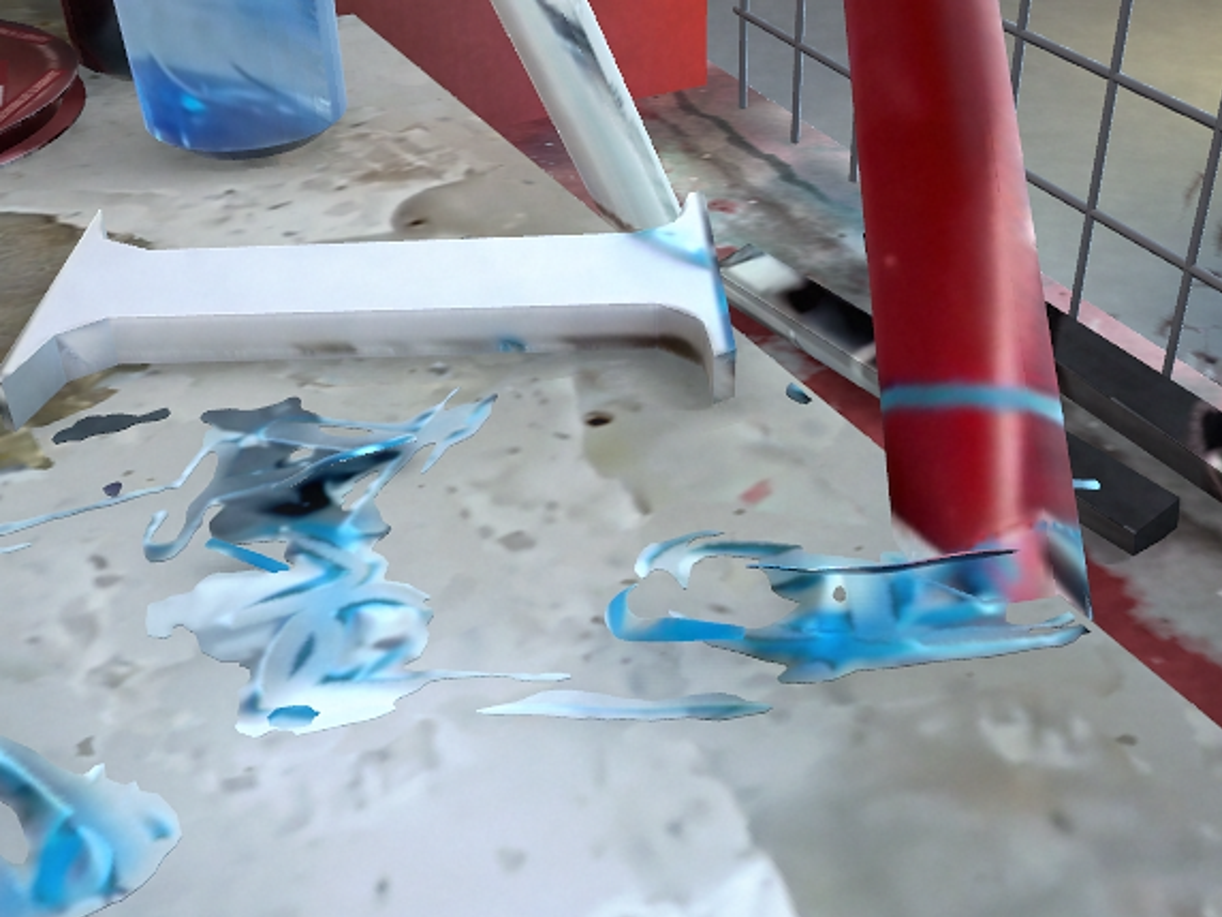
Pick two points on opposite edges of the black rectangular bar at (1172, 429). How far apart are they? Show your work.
Physical span ~ 2.6 cm
Edge pixels: (1155, 457), (1195, 395)
Span in pixels = sqrt((1195 - 1155)**2 + (457 - 395)**2) = 74 px
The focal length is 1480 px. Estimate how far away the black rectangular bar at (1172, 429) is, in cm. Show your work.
Depth = focal length * physical span / span in pixels = 1480 * 2.6 / 74 = 52.0 cm
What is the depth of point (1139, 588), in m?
0.471
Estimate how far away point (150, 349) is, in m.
0.446
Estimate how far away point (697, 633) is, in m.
0.320
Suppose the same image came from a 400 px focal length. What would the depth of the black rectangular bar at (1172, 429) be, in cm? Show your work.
Depth = focal length * physical span / span in pixels = 400 * 2.6 / 74 = 14.1 cm
